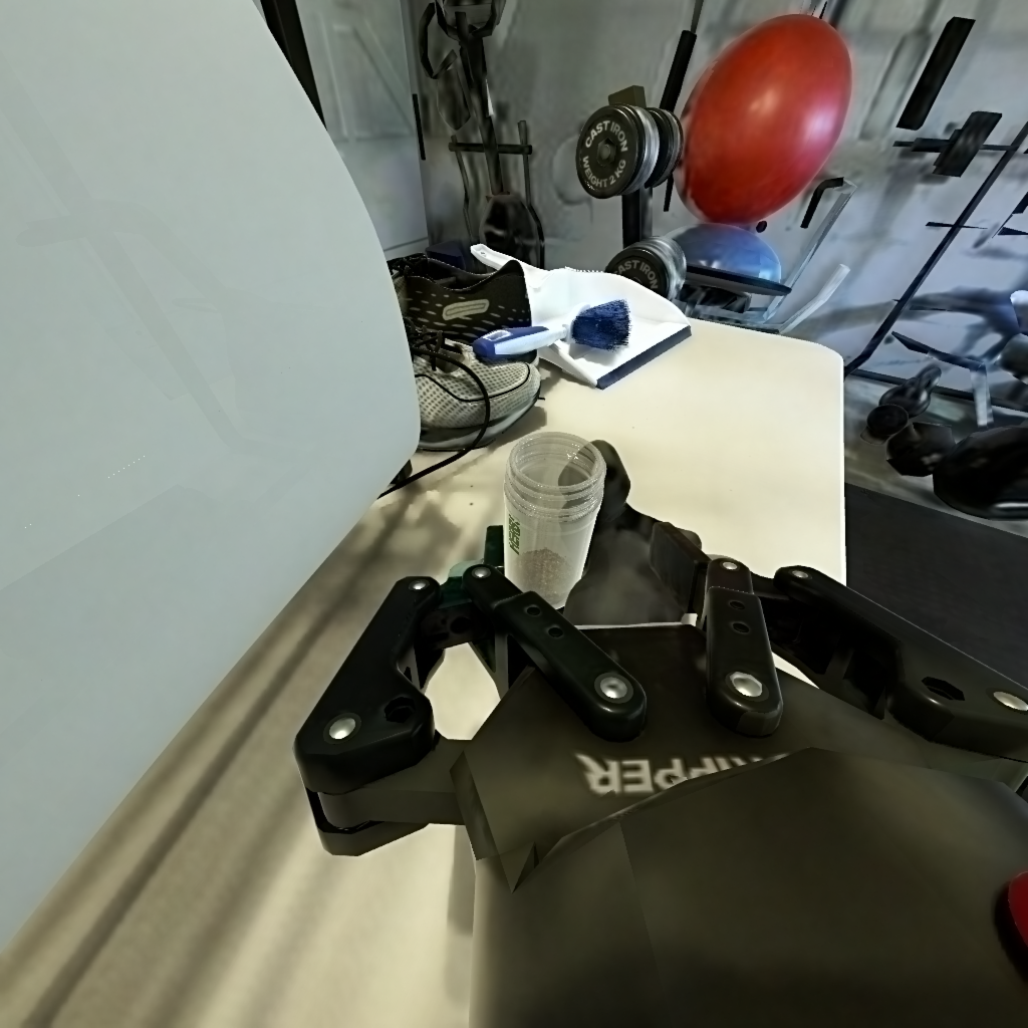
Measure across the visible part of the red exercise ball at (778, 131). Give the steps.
True span ~ 55.0 cm
Edges: (699, 78), (825, 162)
Apparent span = sqrt((825 - 699)**2 + (162 - 78)**2) = 151 px
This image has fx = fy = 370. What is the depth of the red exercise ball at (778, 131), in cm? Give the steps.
Distance = focal length * true span / apparent span = 370 * 55.0 / 151 = 134.8 cm
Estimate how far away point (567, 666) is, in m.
0.07
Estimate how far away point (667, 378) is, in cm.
43.6
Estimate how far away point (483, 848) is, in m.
0.06
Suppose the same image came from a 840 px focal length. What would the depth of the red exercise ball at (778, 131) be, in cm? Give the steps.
Distance = focal length * true span / apparent span = 840 * 55.0 / 151 = 306.0 cm
